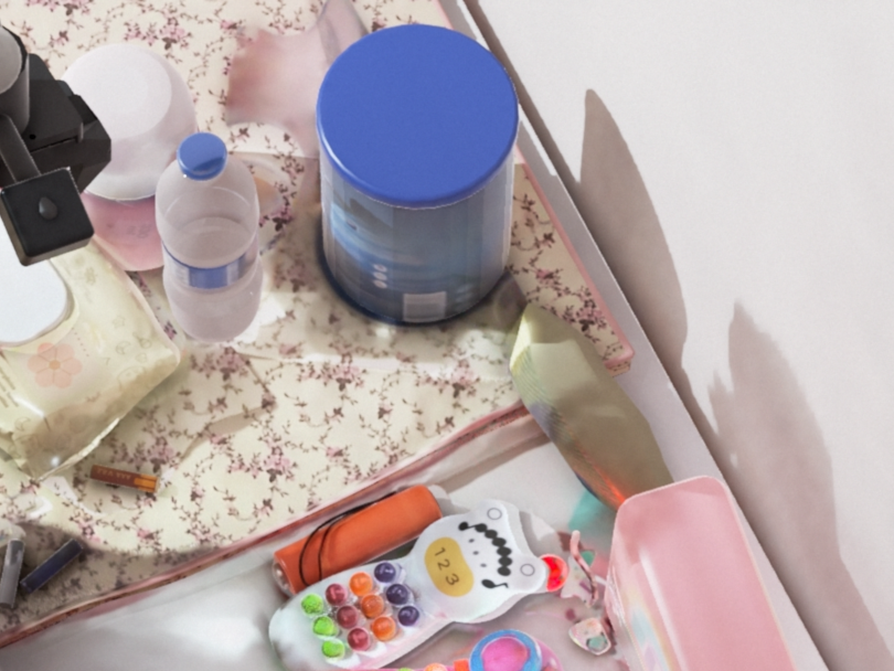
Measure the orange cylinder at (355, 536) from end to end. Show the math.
True size ≈ 11.1 cm
Opposite edges: (275, 577), (434, 497)
Size in pixels = √((434 - 275)² + (577 - 497)²) = 178 px
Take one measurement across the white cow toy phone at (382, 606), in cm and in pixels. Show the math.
True size ≈ 17.0 cm
Opposite edges: (277, 654), (526, 541)
Size in pixels = √((526 - 277)² + (654 - 541)²) = 273 px
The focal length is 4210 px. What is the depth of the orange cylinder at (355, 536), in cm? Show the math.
Depth = focal length × true size / size in pixels = 4210 × 11.1 / 178 = 262.5 cm
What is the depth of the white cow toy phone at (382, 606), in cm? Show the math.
Depth = focal length × true size / size in pixels = 4210 × 17.0 / 273 = 262.2 cm
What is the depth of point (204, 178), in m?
2.493
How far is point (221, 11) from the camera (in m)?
2.764
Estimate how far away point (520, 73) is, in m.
2.763
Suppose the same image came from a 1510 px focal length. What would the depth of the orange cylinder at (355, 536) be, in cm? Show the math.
Depth = focal length × true size / size in pixels = 1510 × 11.1 / 178 = 94.2 cm
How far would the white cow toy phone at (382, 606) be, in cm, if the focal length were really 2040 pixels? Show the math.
Depth = focal length × true size / size in pixels = 2040 × 17.0 / 273 = 127.0 cm
